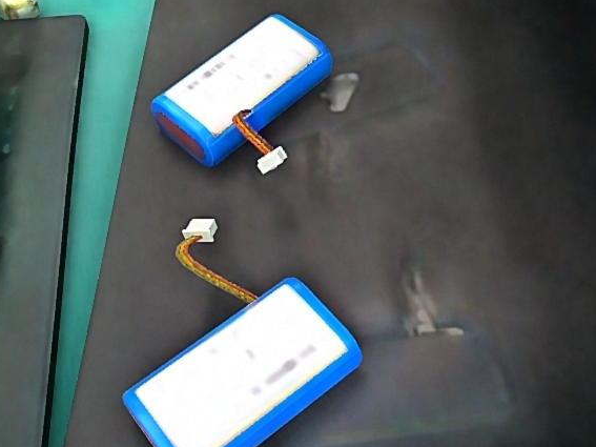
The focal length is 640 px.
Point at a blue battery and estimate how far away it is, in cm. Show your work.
Position in the image: (282, 65)
Opposite edges: (189, 152), (328, 50)
Apparent size = sqrt((328 - 189)^2 + (152 - 50)^2) = 172 px
Actual size ≈ 7.0 cm
Distance from the camera = focal length * actual size / apparent size = 640 * 7.0 / 172 = 26.0 cm
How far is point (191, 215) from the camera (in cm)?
24.0
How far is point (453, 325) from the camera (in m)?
0.21
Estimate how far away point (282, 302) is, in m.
0.20
